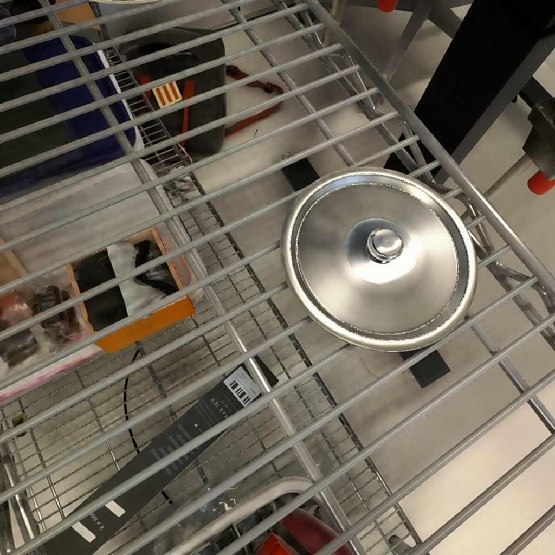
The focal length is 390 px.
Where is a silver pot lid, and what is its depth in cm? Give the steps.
Pixel: (375, 292)
Edges: (286, 213), (470, 305)
Size in the image = √((470 − 286)² + (305 − 213)²) = 206 px
True size ≈ 9.8 cm
Depth = focal length × true size / size in the image = 390 × 9.8 / 206 = 18.6 cm
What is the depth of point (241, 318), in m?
0.911
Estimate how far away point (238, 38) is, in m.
1.224
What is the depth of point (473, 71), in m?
0.424
